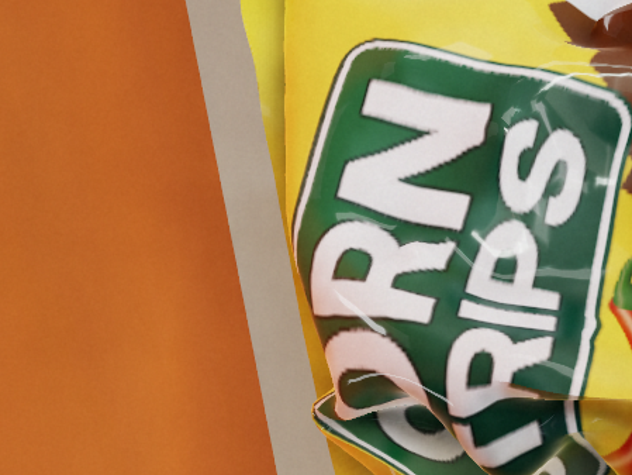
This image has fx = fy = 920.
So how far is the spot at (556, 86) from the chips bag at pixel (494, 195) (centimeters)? Approximately 1.6 cm.
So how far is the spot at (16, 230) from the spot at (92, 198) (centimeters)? Approximately 2.1 cm.
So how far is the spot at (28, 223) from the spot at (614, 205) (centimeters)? Approximately 12.3 cm.
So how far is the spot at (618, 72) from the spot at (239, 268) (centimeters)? Approximately 14.3 cm.
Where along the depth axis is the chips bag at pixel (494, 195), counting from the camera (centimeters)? Approximately 11.6 cm.
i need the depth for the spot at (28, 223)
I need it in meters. Approximately 0.193 m.
